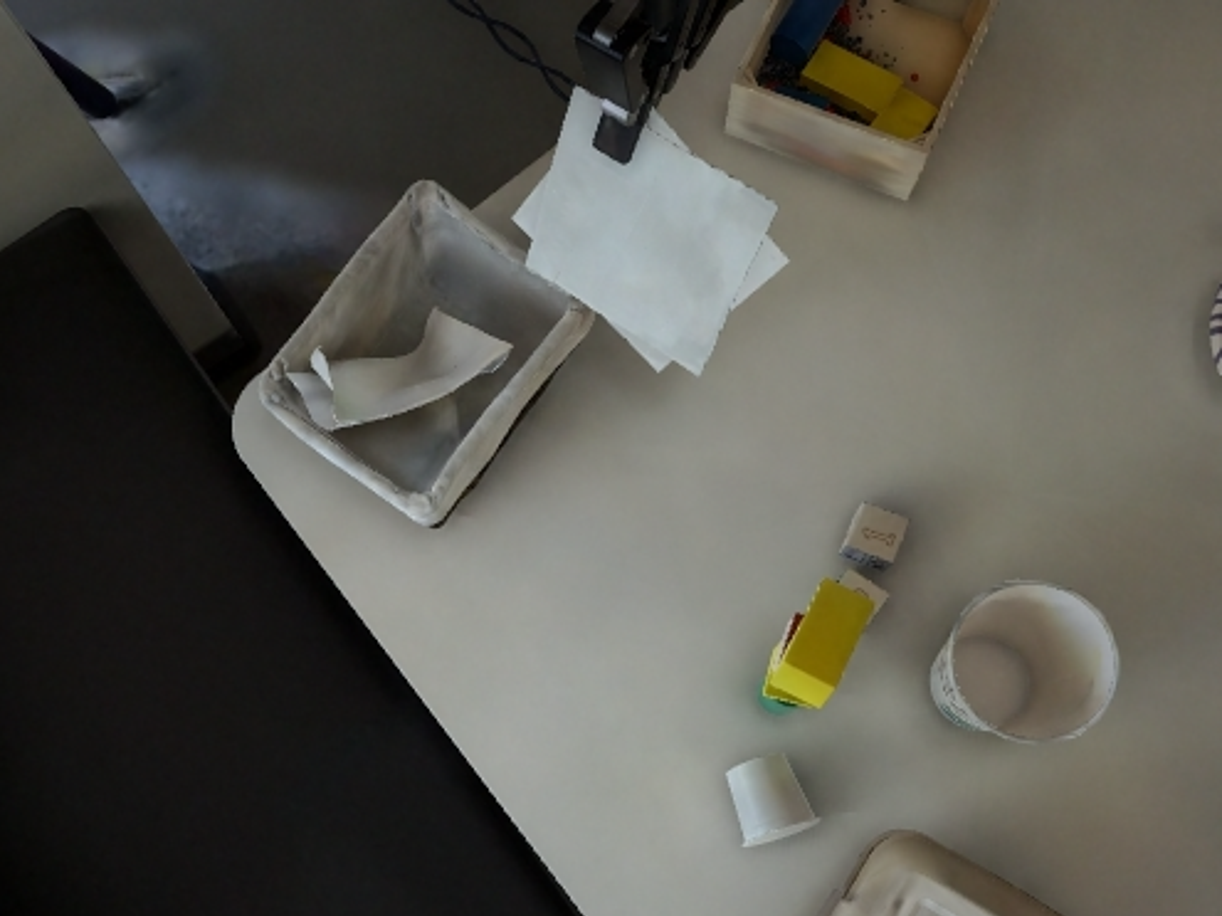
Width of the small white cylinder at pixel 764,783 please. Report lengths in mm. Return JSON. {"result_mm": 40}
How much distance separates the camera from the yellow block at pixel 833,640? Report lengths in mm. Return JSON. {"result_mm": 673}
